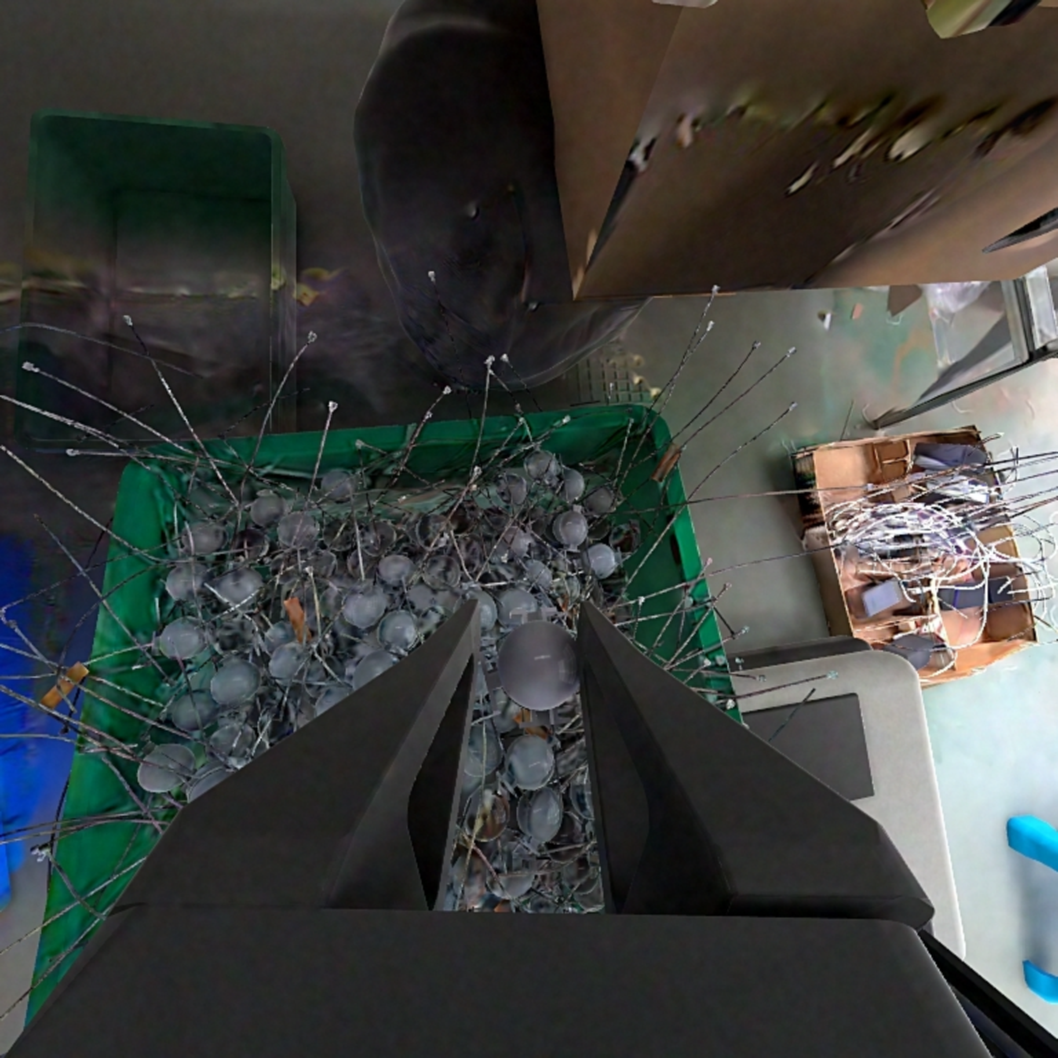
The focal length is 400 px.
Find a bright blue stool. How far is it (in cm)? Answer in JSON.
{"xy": [1029, 828], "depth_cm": 82.3}
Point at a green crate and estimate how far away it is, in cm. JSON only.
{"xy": [234, 660], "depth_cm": 23.9}
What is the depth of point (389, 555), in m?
0.26
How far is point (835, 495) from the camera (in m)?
0.86
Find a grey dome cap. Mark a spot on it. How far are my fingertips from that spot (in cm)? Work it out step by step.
Where the fingertips would meet: at (529, 618), depth ≈ 11.5 cm
Grey dome cap: at (532, 668), depth ≈ 10.4 cm
Forward = object depth − fingertip depth = 10.4 − 11.5 = -1.1 cm
Right of the fingertips ≈ 0.1 cm
Down from the fingertips ≈ 1.1 cm
Total distance = √(forward² + right² + down²) = √((-1.1)² + 0.1² + 1.1²) = 1.6 cm
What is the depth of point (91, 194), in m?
0.69
